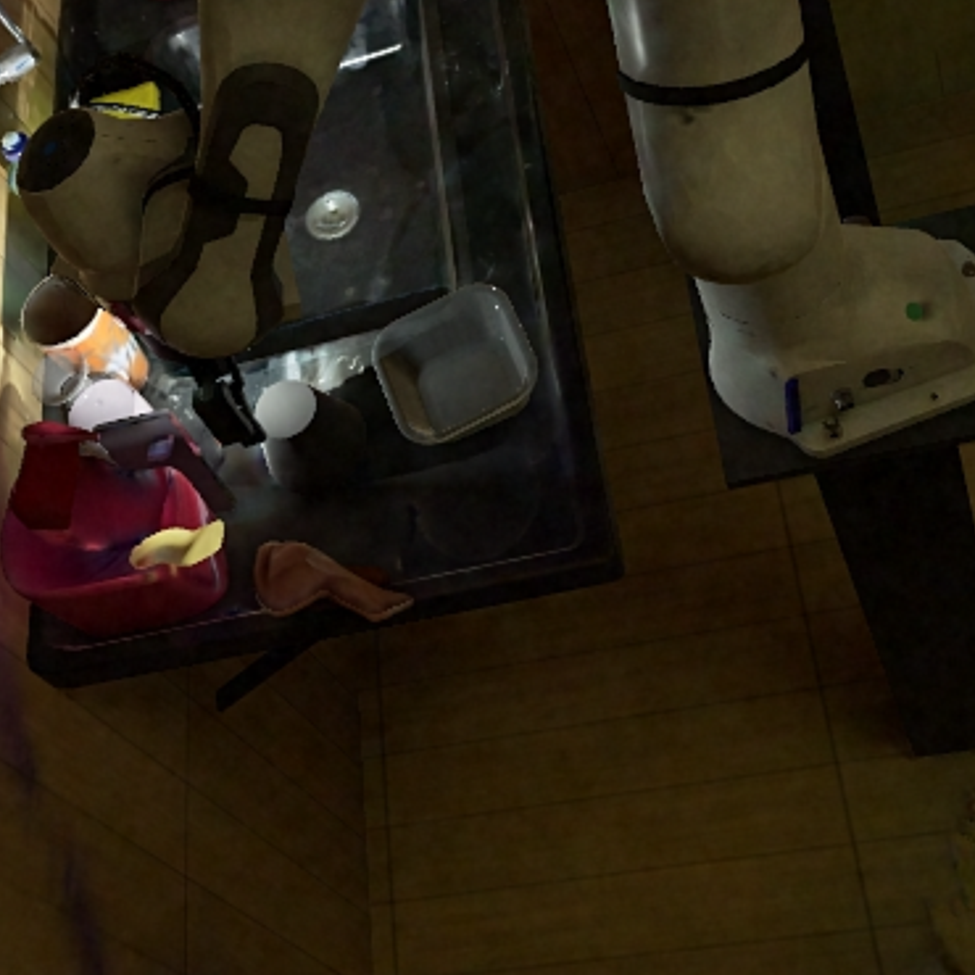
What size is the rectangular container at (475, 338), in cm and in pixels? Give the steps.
True size ≈ 12.9 cm
Edges: (385, 396), (524, 334)
Size in pixels = √((524 − 385)² + (396 − 334)²) = 152 px
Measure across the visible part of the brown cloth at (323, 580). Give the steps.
True size ≈ 10.8 cm
Edges: (253, 577), (385, 584)
Size in pixels = √((385 − 253)² + (584 − 577)²) = 132 px
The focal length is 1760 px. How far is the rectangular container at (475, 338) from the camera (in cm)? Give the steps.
Distance from the camera = focal length × true size ÷ size in pixels = 1760 × 12.9 ÷ 152 = 149.4 cm
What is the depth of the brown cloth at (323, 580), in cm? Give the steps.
Distance from the camera = focal length × true size ÷ size in pixels = 1760 × 10.8 ÷ 132 = 144.0 cm
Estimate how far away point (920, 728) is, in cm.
192.4
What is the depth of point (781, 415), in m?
1.346
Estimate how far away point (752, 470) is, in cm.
136.5
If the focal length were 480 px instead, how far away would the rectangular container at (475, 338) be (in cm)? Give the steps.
Distance from the camera = focal length × true size ÷ size in pixels = 480 × 12.9 ÷ 152 = 40.7 cm
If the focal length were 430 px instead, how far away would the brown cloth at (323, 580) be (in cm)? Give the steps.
Distance from the camera = focal length × true size ÷ size in pixels = 430 × 10.8 ÷ 132 = 35.2 cm
